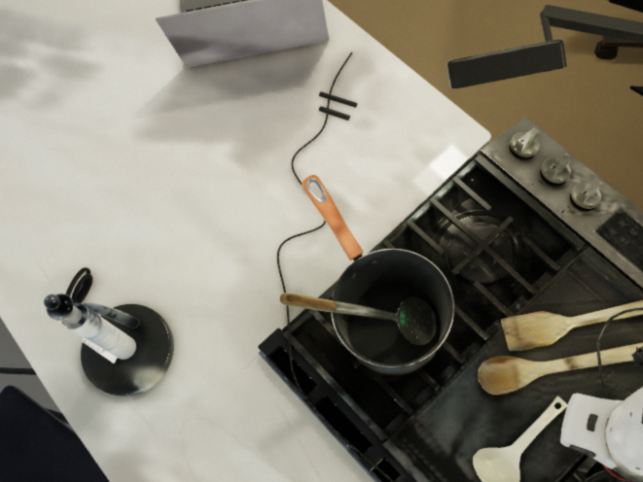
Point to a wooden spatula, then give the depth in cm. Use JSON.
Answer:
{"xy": [515, 327], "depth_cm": 131.0}

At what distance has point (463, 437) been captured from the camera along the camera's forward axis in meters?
1.263

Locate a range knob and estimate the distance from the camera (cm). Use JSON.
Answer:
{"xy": [528, 140], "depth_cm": 142.5}

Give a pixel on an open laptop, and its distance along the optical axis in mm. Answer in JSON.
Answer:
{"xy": [241, 29], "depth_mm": 1491}

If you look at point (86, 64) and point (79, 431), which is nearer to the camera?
point (79, 431)

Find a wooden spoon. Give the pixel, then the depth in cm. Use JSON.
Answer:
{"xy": [496, 376], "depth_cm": 128.5}

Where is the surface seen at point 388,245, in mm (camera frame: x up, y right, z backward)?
(-8, 120, -1392)

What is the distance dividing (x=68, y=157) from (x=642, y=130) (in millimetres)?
1755

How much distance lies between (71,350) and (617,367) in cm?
95.5

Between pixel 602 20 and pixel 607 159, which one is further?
pixel 607 159

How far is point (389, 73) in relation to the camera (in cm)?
155.3

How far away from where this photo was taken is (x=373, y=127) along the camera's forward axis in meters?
1.514

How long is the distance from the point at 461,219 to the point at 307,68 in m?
0.445

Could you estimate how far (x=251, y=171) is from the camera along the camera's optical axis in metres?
1.511

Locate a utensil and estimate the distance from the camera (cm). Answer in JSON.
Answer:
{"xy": [503, 474], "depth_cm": 123.1}

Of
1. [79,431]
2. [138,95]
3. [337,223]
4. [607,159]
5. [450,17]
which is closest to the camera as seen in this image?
[337,223]

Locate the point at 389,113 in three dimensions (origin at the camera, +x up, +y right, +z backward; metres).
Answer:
(0.251, 0.133, -1.521)

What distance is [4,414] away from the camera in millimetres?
1660

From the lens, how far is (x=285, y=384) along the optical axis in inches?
53.41

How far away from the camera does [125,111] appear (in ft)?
5.230

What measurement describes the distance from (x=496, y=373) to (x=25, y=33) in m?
1.214

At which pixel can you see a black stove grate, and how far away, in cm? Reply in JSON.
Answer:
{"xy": [389, 429], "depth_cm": 129.8}

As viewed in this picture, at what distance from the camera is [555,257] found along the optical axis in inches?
55.20
